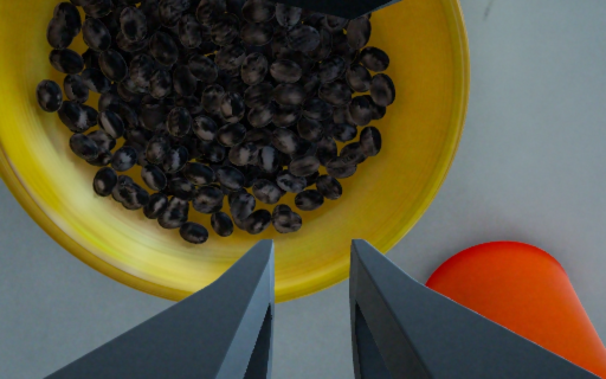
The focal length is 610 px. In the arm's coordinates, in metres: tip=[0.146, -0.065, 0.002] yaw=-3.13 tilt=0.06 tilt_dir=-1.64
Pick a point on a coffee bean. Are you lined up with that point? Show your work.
Coffee bean: at (102, 87)
Where the gripper would land: (307, 131)
Error right in the picture ≈ -0.069 m
Error up in the picture ≈ 0.016 m
Picture right, in the arm's axes = (cos(yaw), sin(yaw)) = (cos(-3.13), sin(-3.13)) = (-1.000, -0.012)
Picture up, in the arm's axes = (-sin(yaw), cos(yaw)) = (0.012, -1.000)
Move = error right × picture right + error up × picture up = -0.069 × (-1.000, -0.012) + 0.016 × (0.012, -1.000) = (0.069, -0.015) m
Target = tip + move = (0.146, -0.065) + (0.069, -0.015) = (0.215, -0.080) m
Length of the move = √(0.069² + (-0.015)²) = 0.071 m
Lined up (within 0.02 m)? 0.071 ≥ 0.02, so no
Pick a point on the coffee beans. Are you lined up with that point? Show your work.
Coffee beans: at (257, 81)
Where the gripper would land: (307, 131)
Error right in the picture ≈ -0.017 m
Error up in the picture ≈ 0.018 m
Picture right, in the arm's axes = (cos(yaw), sin(yaw)) = (cos(-3.13), sin(-3.13)) = (-1.000, -0.012)
Picture up, in the arm's axes = (-sin(yaw), cos(yaw)) = (0.012, -1.000)
Move = error right × picture right + error up × picture up = -0.017 × (-1.000, -0.012) + 0.018 × (0.012, -1.000) = (0.017, -0.018) m
Target = tip + move = (0.146, -0.065) + (0.017, -0.018) = (0.163, -0.083) m
Length of the move = √(0.017² + (-0.018)²) = 0.025 m
Lined up (within 0.02 m)? 0.025 ≥ 0.02, so no
